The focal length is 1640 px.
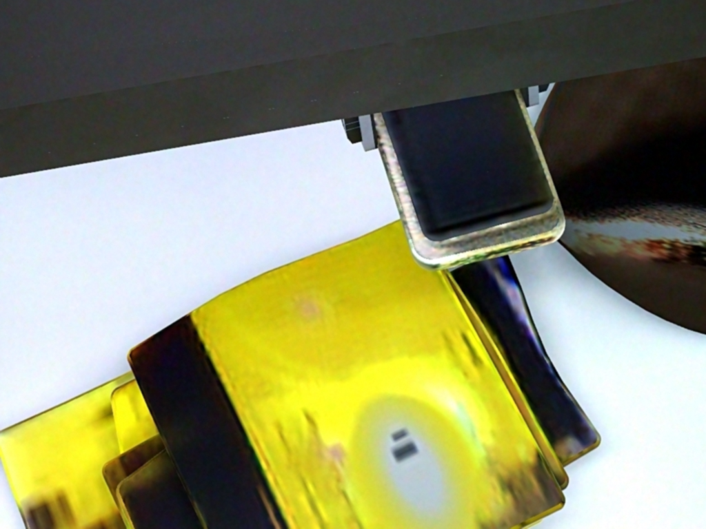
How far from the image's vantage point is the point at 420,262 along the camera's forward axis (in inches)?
29.88

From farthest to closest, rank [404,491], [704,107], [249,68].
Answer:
[704,107]
[404,491]
[249,68]

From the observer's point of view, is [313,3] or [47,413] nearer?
[313,3]

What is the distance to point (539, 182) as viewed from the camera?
76.8cm

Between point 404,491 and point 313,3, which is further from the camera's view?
point 404,491

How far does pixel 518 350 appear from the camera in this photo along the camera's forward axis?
883 mm

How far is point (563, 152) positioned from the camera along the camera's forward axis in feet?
3.00

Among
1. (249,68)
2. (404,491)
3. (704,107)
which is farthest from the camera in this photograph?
(704,107)

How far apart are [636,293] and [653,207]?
6.2 cm

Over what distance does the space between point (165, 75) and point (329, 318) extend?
60.0cm

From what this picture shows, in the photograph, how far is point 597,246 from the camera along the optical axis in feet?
2.83

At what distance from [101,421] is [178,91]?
63.2 centimetres

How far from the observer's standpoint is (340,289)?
0.89m

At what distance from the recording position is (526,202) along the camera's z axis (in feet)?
2.51

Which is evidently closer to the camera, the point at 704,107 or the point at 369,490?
the point at 369,490

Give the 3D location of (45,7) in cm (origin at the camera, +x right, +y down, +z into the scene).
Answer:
(-5.4, -4.5, 28.8)

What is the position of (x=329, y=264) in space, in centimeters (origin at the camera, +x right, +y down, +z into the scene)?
(-1.3, 0.0, 89.0)

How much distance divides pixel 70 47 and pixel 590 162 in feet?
2.08

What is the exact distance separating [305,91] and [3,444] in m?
0.64

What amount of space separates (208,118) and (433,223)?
1.543 ft

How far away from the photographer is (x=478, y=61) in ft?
0.96

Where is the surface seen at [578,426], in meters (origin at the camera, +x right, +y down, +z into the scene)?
(0.119, 0.085, 0.866)

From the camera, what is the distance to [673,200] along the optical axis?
33.02 inches
